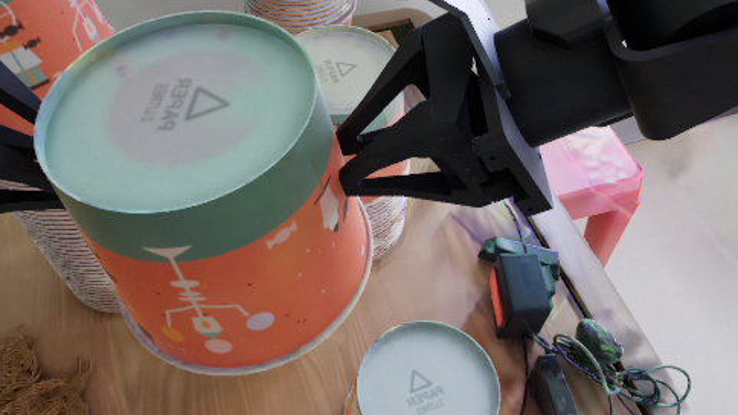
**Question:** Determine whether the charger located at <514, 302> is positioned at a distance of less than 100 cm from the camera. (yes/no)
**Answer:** yes

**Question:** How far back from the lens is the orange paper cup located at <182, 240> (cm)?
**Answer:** Maybe 24.2 cm.

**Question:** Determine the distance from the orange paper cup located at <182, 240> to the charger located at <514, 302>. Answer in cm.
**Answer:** 48.2 cm

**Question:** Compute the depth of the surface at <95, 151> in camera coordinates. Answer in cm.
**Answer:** Roughly 26.0 cm from the viewpoint.

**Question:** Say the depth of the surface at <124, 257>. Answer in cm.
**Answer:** 25.7 cm, roughly.

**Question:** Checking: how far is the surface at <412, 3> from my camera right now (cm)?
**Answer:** 115.3 cm, roughly.

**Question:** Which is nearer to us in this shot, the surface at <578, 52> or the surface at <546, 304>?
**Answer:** It looks like the surface at <578, 52> is nearer.

